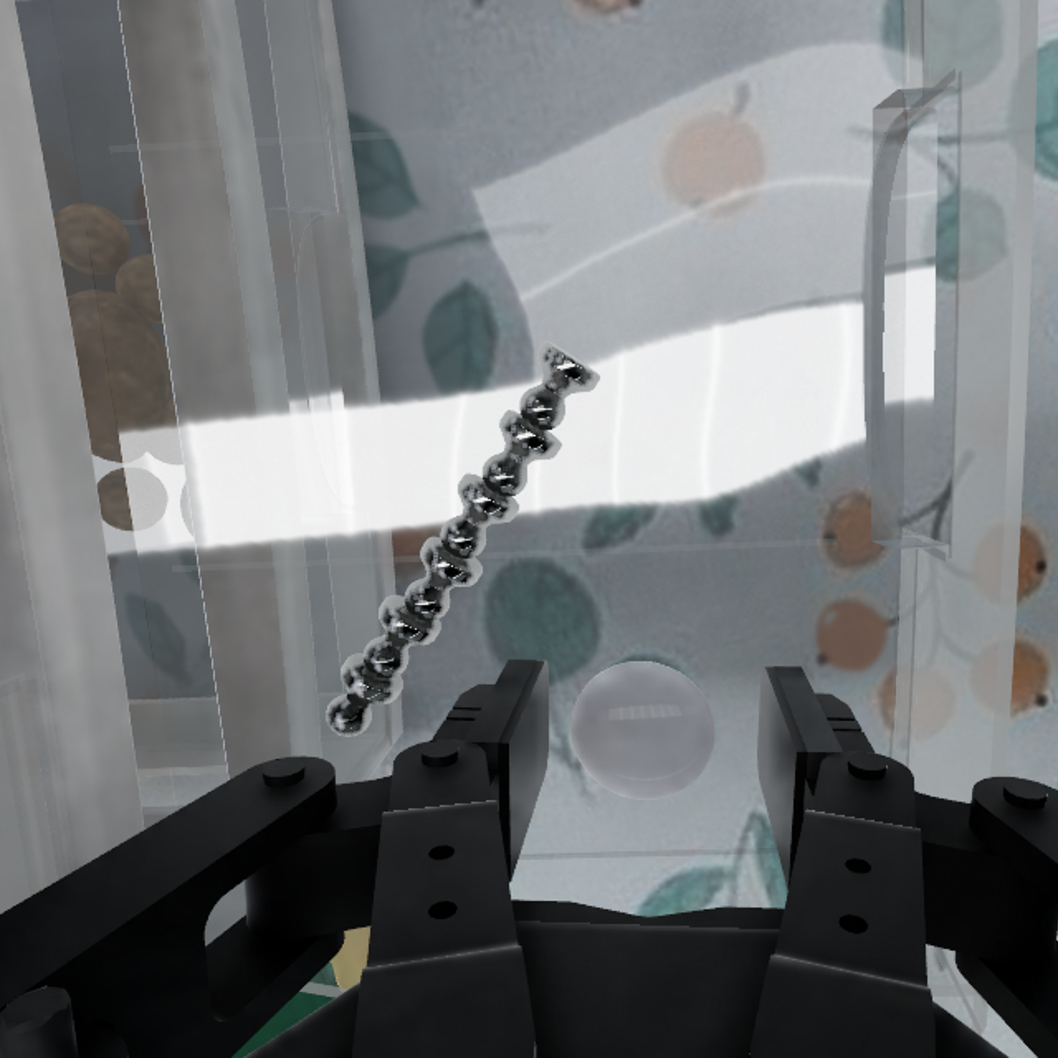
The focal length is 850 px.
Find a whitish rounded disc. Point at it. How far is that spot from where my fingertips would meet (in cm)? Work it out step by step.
Where the fingertips would meet: pixel (653, 724), depth: about 15.3 cm
Whitish rounded disc: pixel (648, 718), depth: about 15.2 cm
Forward = object depth - fingertip depth = 15.2 - 15.3 = -0.1 cm
Right of the fingertips: about -0.1 cm
Down from the fingertips: about -0.1 cm
Distance = sqrt(forward^2 + right^2 + down^2) = sqrt((-0.1)^2 + (-0.1)^2 + (-0.1)^2) = 0.2 cm
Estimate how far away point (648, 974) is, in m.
0.076
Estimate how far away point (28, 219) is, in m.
0.101
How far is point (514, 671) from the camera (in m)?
0.146
